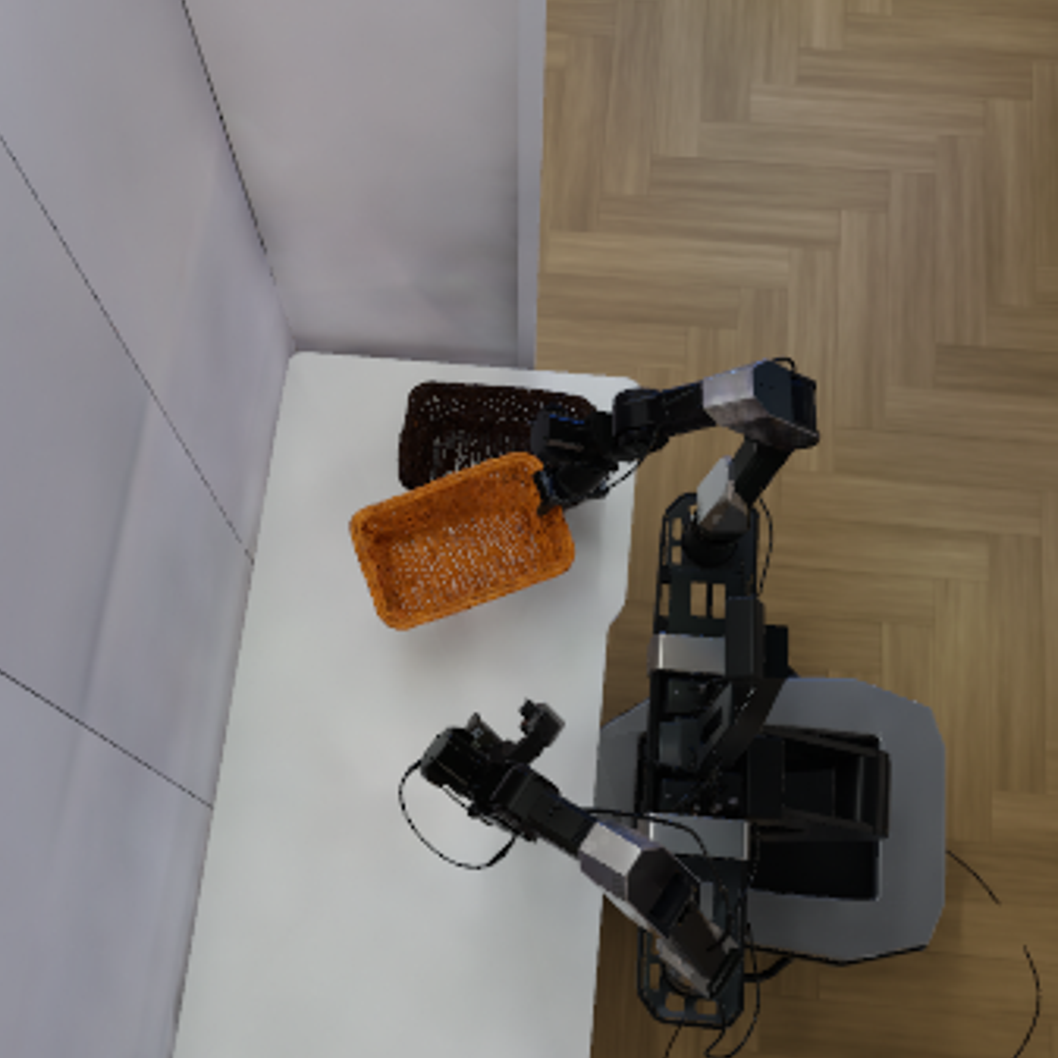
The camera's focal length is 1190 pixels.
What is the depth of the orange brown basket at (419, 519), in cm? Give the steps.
Physical span ≈ 19.5 cm
Opposite edges: (439, 480), (484, 602)
Span in pixels = √((484 - 439)² + (602 - 480)²) = 130 px
Depth = focal length × physical span / span in pixels = 1190 × 19.5 / 130 = 178.5 cm
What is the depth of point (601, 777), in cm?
232.9
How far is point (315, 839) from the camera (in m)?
1.810
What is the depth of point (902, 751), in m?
2.321
